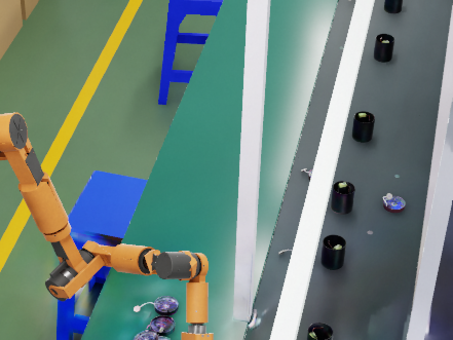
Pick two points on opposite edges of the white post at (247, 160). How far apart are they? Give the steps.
Real size: about 4.5 cm
Opposite edges: (240, 160), (260, 161)
Size in pixels = sqrt((260 - 240)^2 + (161 - 160)^2) = 20 px
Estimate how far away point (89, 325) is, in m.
2.906
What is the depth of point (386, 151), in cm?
346.5
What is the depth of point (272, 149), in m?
3.452
